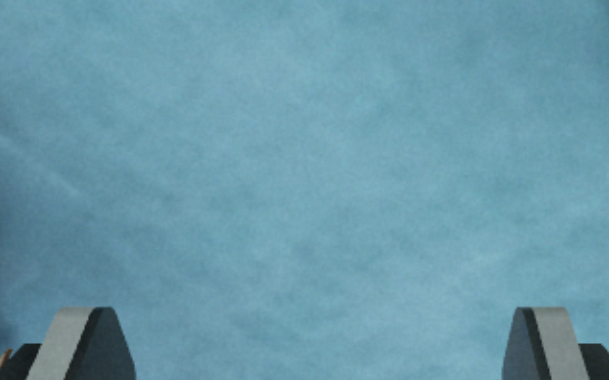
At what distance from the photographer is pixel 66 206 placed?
27.9 centimetres

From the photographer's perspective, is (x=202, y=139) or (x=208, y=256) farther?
(x=208, y=256)

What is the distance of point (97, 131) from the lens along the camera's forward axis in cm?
25.7

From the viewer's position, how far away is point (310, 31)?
0.228m

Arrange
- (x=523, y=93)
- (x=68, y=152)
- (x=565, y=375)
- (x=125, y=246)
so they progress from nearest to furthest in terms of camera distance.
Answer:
(x=565, y=375), (x=523, y=93), (x=68, y=152), (x=125, y=246)

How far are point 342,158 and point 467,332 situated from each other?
0.373 feet

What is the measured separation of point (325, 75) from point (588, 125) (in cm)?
9.7

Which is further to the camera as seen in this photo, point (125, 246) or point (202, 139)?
point (125, 246)

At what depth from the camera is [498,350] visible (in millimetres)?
319

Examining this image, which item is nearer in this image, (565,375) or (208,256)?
(565,375)

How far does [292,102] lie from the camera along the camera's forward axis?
9.62 inches

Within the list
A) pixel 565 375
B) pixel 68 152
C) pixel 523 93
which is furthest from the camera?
pixel 68 152

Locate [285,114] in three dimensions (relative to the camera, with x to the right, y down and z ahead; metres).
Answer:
(-0.007, -0.027, 0.247)

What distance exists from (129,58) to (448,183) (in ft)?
0.404

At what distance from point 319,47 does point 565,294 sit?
0.158 meters

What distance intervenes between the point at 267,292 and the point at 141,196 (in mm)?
70

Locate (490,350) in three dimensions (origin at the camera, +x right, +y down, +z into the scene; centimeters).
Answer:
(8.9, 7.6, 31.9)

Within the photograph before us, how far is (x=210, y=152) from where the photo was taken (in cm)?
25.9

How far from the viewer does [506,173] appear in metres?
0.257

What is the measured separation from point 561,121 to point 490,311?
10.1 centimetres

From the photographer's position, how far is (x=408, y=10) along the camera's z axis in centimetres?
22.1

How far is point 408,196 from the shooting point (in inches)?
10.49

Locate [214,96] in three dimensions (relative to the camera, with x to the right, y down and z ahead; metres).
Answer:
(-0.031, -0.032, 0.245)
